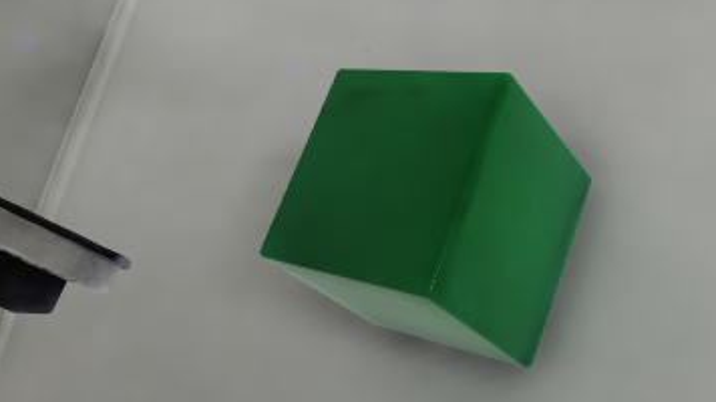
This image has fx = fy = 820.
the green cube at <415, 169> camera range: 6.8 inches
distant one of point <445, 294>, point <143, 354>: point <143, 354>
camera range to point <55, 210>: 13.4 inches
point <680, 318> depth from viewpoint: 7.1 inches
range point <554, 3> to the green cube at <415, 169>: 3.7 inches
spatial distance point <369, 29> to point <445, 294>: 5.6 inches
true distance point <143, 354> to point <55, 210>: 3.9 inches
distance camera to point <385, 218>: 6.7 inches
